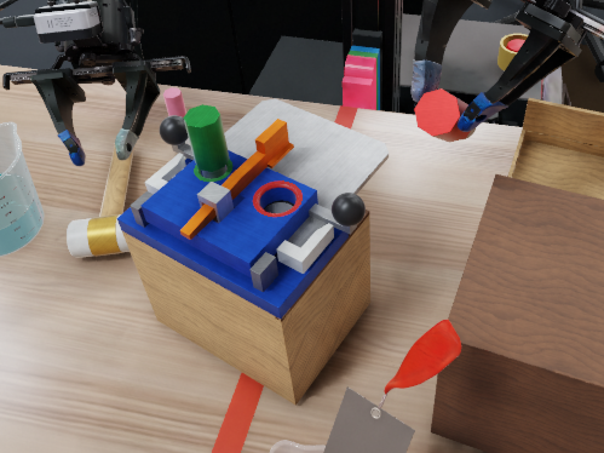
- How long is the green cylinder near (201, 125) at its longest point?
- 53 mm
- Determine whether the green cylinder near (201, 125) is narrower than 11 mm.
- nope
